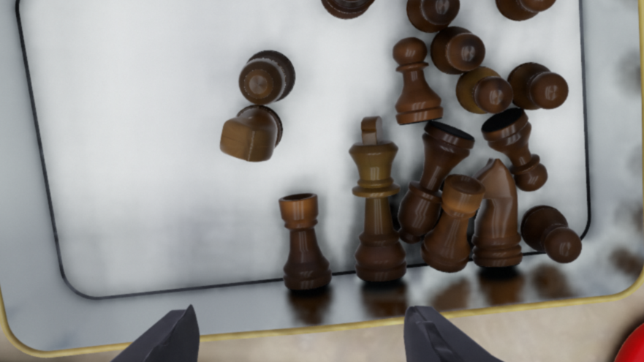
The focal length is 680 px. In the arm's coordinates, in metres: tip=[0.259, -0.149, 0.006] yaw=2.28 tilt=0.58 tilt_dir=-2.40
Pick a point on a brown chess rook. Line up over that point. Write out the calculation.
Brown chess rook: at (448, 257)
Spot straight below the gripper: (313, 200)
Error right in the picture ≈ 0.045 m
Error up in the picture ≈ -0.019 m
Picture right, in the arm's axes = (cos(yaw), sin(yaw)) = (cos(2.28), sin(2.28)) = (-0.651, 0.759)
Picture up, in the arm's axes = (-sin(yaw), cos(yaw)) = (-0.759, -0.651)
Move = error right * picture right + error up * picture up = 0.045 * (-0.651, 0.759) + (-0.019) * (-0.759, -0.651) = (-0.015, 0.047) m
New position = tip + move = (0.259, -0.149) + (-0.015, 0.047) = (0.244, -0.102) m
Distance to move = sqrt((-0.015)^2 + 0.047^2) = 0.049 m
Lined up before the move (within 0.02 m)? 0.049 >= 0.02, so no
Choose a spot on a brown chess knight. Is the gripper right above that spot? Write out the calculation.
Brown chess knight: at (501, 235)
Spot straight below the gripper: (313, 200)
Error right in the picture ≈ 0.063 m
Error up in the picture ≈ -0.012 m
Picture right, in the arm's axes = (cos(yaw), sin(yaw)) = (cos(2.28), sin(2.28)) = (-0.651, 0.759)
Picture up, in the arm's axes = (-sin(yaw), cos(yaw)) = (-0.759, -0.651)
Move = error right * picture right + error up * picture up = 0.063 * (-0.651, 0.759) + (-0.012) * (-0.759, -0.651) = (-0.032, 0.056) m
New position = tip + move = (0.259, -0.149) + (-0.032, 0.056) = (0.227, -0.093) m
Distance to move = sqrt((-0.032)^2 + 0.056^2) = 0.064 m
Lined up (within 0.02 m)? 0.064 >= 0.02, so no
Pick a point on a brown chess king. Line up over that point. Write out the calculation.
Brown chess king: at (386, 264)
Spot straight below the gripper: (313, 200)
Error right in the picture ≈ 0.024 m
Error up in the picture ≈ -0.021 m
Picture right, in the arm's axes = (cos(yaw), sin(yaw)) = (cos(2.28), sin(2.28)) = (-0.651, 0.759)
Picture up, in the arm's axes = (-sin(yaw), cos(yaw)) = (-0.759, -0.651)
Move = error right * picture right + error up * picture up = 0.024 * (-0.651, 0.759) + (-0.021) * (-0.759, -0.651) = (0.000, 0.032) m
New position = tip + move = (0.259, -0.149) + (0.000, 0.032) = (0.259, -0.117) m
Distance to move = sqrt(0.000^2 + 0.032^2) = 0.032 m
Lined up before the move (within 0.02 m)? 0.032 >= 0.02, so no
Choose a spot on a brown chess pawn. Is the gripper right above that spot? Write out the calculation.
Brown chess pawn: at (557, 239)
Spot straight below the gripper: (313, 200)
Error right in the picture ≈ 0.077 m
Error up in the picture ≈ -0.010 m
Picture right, in the arm's axes = (cos(yaw), sin(yaw)) = (cos(2.28), sin(2.28)) = (-0.651, 0.759)
Picture up, in the arm's axes = (-sin(yaw), cos(yaw)) = (-0.759, -0.651)
Move = error right * picture right + error up * picture up = 0.077 * (-0.651, 0.759) + (-0.010) * (-0.759, -0.651) = (-0.043, 0.065) m
New position = tip + move = (0.259, -0.149) + (-0.043, 0.065) = (0.216, -0.084) m
Distance to move = sqrt((-0.043)^2 + 0.065^2) = 0.078 m
Lined up (within 0.02 m)? 0.078 >= 0.02, so no
